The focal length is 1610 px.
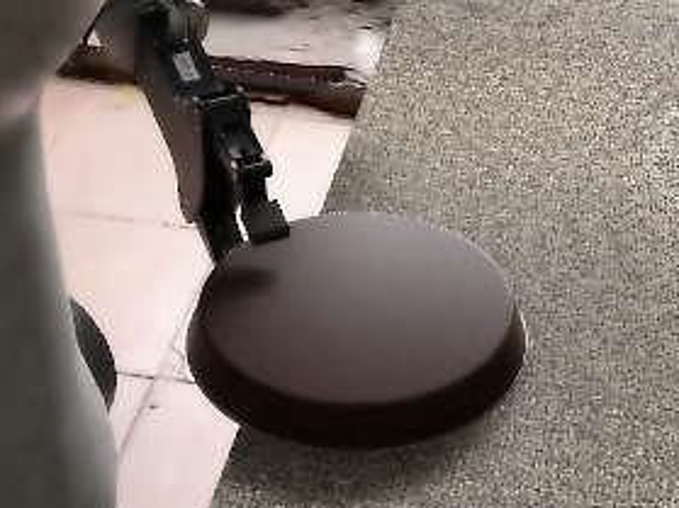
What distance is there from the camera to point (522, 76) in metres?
0.927

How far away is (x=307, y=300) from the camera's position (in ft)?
2.383

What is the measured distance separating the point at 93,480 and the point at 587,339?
267 millimetres

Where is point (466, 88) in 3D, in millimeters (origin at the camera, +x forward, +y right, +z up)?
(916, 72, 94)

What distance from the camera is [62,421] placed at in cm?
54.5

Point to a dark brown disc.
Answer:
(332, 295)

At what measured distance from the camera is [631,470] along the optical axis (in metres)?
0.667

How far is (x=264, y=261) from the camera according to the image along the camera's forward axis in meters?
0.750

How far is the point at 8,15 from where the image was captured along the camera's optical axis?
0.382 metres

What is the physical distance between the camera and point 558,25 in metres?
0.976

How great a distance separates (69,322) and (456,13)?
0.500 meters

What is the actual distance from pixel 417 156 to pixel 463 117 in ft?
0.156

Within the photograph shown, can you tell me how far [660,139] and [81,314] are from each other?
382mm

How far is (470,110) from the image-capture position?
89.7cm

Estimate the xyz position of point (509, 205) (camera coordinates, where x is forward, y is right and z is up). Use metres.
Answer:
(0.823, 0.088, 0.025)
